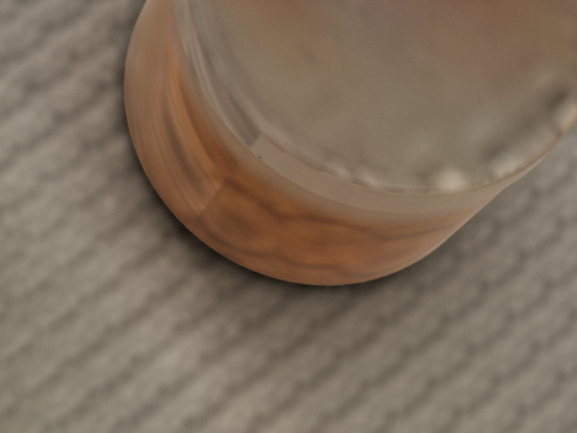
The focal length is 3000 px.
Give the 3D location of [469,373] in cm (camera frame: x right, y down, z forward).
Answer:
(3.7, 3.2, 61.7)

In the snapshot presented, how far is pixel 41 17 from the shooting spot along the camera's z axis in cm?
61.6

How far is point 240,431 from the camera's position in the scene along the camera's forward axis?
0.60 metres

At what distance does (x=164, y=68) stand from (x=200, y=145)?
0.02 metres

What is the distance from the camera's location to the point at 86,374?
0.60 metres

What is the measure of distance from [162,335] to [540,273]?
8.3 cm

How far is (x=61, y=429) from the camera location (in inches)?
23.29

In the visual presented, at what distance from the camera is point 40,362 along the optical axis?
0.59m

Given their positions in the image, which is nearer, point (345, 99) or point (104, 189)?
point (345, 99)

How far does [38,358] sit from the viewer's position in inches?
23.41

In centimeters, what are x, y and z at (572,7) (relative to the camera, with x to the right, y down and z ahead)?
(5.4, -4.0, 57.1)

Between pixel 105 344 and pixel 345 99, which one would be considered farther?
pixel 105 344

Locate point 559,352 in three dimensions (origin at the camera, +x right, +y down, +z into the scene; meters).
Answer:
(0.056, 0.028, 0.623)

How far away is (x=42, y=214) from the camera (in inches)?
23.77

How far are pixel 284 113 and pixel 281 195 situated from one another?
2.3 cm

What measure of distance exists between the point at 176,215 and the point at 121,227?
11 millimetres

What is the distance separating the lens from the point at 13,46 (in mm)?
613

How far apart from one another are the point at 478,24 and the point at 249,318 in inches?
3.31

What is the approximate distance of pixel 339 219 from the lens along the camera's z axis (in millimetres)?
569

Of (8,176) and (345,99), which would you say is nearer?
(345,99)

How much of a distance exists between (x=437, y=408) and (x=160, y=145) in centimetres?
7.9
